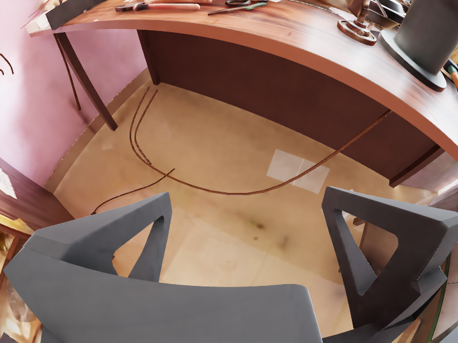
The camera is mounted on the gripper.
Relative to my fingertips, how far to the side is the scissors? I need it in cm.
Answer: 4.6 centimetres to the right
what correction lines the end effector up with the spot at pixel (219, 12)? horizontal and vertical
I need it in cm.
Answer: 2.4 centimetres to the left; 16.7 centimetres up
Move the jaws to point at the spot at pixel (367, 36): how far each way? I need it in cm.
Answer: 20.1 centimetres to the right; 15.9 centimetres up
how far in front of the tool tip is the scissors, along the approach
I need it in cm.
Answer: 26.0 centimetres
Depth of the spot at pixel (367, 36) from the viewer? I need it in cm.
Answer: 20.9 centimetres
what's the side-to-side gap from the fingers to the spot at pixel (288, 27)
I need it in cm.
Answer: 6.7 centimetres to the right
